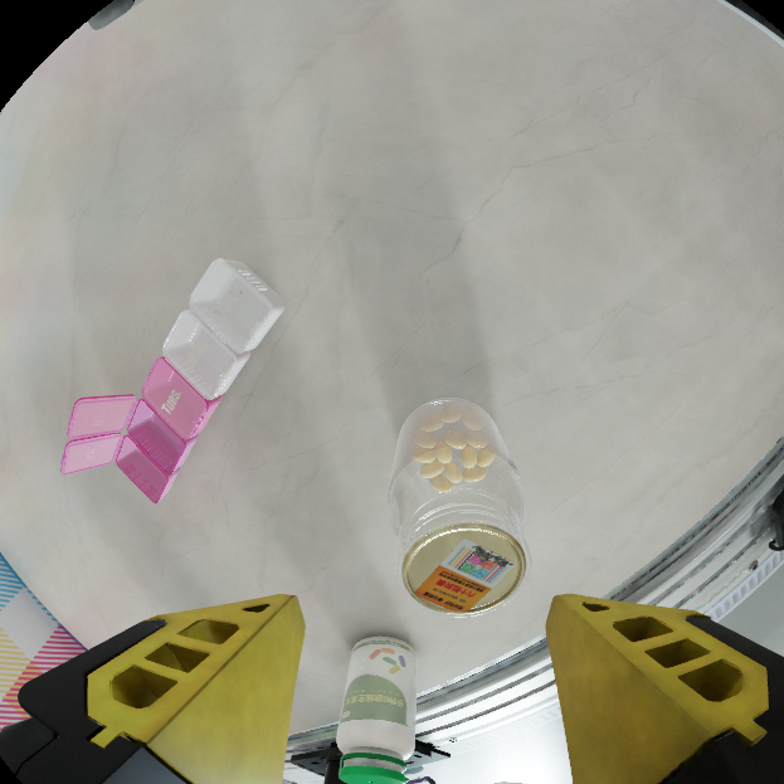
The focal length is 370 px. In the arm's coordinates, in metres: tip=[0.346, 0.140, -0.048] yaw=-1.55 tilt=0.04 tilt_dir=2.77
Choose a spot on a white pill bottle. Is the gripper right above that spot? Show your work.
White pill bottle: pixel (384, 748)
Where the gripper would land: (425, 582)
Offset right in the image ≈ -0.023 m
Offset up in the image ≈ -0.154 m
Image right, in the arm's axes = (cos(yaw), sin(yaw)) = (cos(-1.55), sin(-1.55)) = (0.021, -1.000)
Image up, in the arm's axes = (-sin(yaw), cos(yaw)) = (1.000, 0.021)
Move = offset right * image right + offset up * image up = -0.023 * (0.021, -1.000) + (-0.154) * (1.000, 0.021) = (-0.154, 0.020) m
New position = tip + move = (0.346, 0.140) + (-0.154, 0.020) = (0.192, 0.160) m
Length of the move = sqrt((-0.154)^2 + 0.020^2) = 0.155 m
Lined up (within 0.02 m)? 0.155 >= 0.02, so no
